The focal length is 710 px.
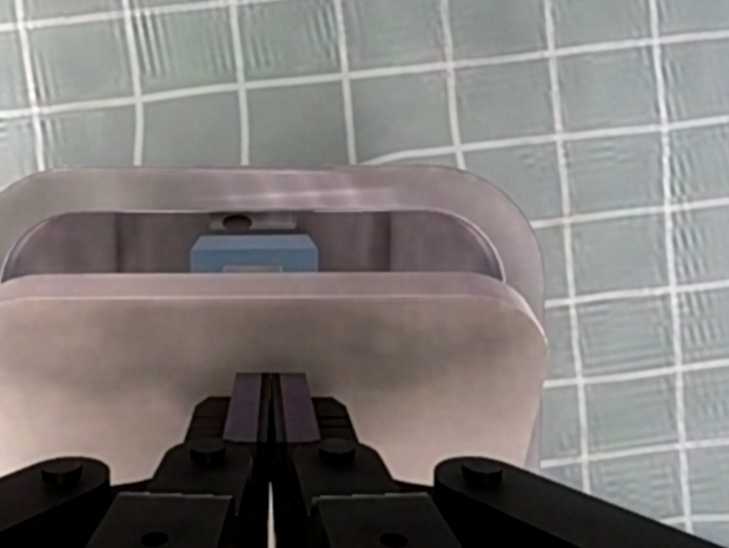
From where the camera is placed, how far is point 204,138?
32.0 cm

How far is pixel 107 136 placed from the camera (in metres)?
0.31

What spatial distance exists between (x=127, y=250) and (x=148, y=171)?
0.556 feet

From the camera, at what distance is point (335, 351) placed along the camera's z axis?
14.1 cm

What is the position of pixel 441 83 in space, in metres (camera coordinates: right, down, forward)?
(0.034, -0.090, 0.333)

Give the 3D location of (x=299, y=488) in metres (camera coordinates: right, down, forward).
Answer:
(-0.009, 0.026, 0.090)

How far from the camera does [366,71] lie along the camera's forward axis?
0.33 metres

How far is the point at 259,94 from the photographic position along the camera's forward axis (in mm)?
321

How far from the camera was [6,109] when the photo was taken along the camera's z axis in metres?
0.30

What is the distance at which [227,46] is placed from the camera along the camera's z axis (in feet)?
1.03

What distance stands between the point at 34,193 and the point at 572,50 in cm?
26.7

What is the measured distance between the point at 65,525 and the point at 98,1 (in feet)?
0.93

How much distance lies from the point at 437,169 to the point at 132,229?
19.2 cm

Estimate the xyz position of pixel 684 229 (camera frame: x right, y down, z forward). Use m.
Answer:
(0.150, -0.023, 0.363)

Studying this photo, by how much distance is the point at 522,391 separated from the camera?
0.15 m

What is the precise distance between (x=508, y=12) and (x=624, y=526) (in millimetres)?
292

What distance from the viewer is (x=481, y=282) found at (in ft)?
0.47
